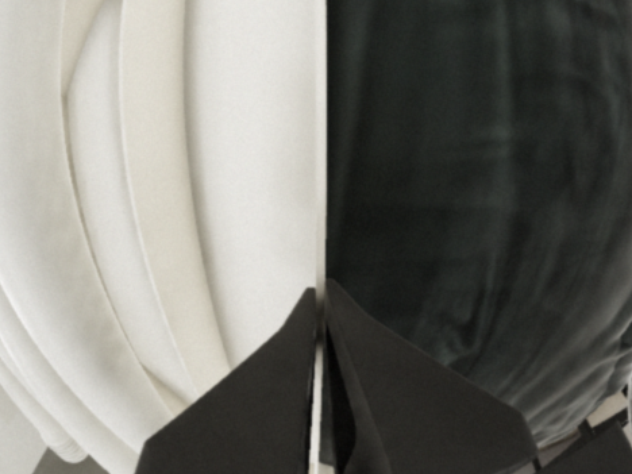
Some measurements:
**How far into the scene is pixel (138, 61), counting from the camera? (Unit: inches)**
2.4 inches.

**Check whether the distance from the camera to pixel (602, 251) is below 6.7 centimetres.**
No.

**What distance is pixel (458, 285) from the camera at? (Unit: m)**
0.120 metres.

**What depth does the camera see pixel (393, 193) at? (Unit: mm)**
104 millimetres.

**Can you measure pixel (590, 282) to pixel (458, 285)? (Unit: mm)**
113 millimetres.

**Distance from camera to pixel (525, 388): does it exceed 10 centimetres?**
Yes.

